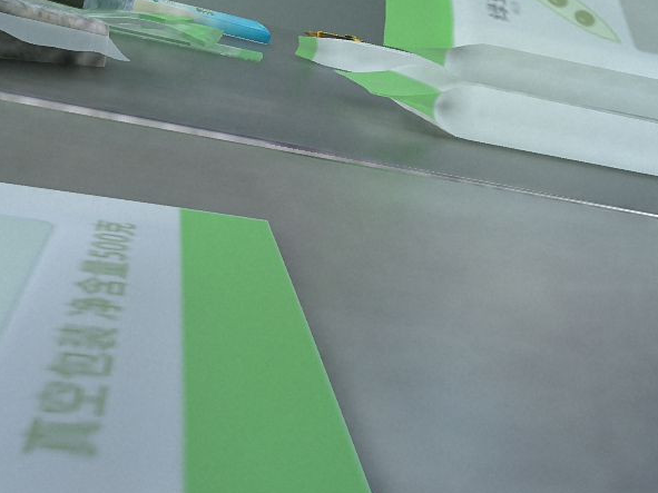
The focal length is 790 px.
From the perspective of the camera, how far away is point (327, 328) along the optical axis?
15.0 centimetres

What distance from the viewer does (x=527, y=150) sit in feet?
1.63

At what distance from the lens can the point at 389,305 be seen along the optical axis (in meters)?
0.17

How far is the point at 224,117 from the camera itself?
377 mm

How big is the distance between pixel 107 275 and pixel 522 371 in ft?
0.26

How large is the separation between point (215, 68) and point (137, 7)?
0.49 metres

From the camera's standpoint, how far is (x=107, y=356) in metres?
0.12

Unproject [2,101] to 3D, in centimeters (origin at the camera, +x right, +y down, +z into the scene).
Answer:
(-12.3, -5.5, 29.8)

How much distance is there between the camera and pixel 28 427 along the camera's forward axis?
0.307 ft

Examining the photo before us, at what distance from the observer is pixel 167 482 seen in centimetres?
8.9

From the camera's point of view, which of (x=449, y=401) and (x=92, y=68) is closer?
(x=449, y=401)

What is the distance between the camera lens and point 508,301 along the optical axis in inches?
7.54

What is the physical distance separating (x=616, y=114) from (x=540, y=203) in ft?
0.69

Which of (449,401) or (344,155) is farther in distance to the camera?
(344,155)

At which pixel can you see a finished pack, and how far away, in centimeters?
[552, 120], 49.8 centimeters

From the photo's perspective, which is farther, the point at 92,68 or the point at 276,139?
the point at 92,68

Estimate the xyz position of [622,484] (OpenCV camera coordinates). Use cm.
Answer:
(4.3, 3.5, 11.7)

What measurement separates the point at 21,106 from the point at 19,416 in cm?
22.9
